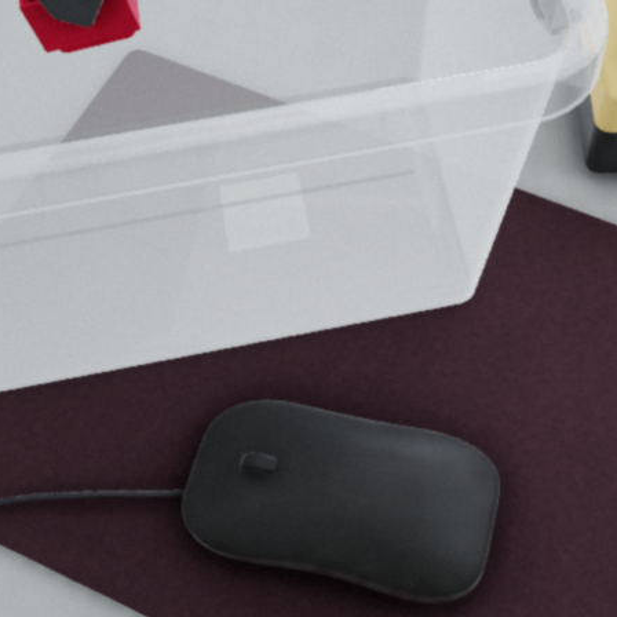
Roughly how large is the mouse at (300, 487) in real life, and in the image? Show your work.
Real size ≈ 12.5 cm
Edges: (194, 462), (491, 532)
Size in the image = √((491 - 194)² + (532 - 462)²) = 305 px
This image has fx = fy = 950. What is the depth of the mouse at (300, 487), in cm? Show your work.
Distance = focal length · real size / size in the image = 950 · 12.5 / 305 = 38.9 cm
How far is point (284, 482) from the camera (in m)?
0.37
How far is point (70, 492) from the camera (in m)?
0.40
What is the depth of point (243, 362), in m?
0.43
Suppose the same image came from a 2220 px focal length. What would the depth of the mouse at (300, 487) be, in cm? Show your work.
Distance = focal length · real size / size in the image = 2220 · 12.5 / 305 = 91.0 cm
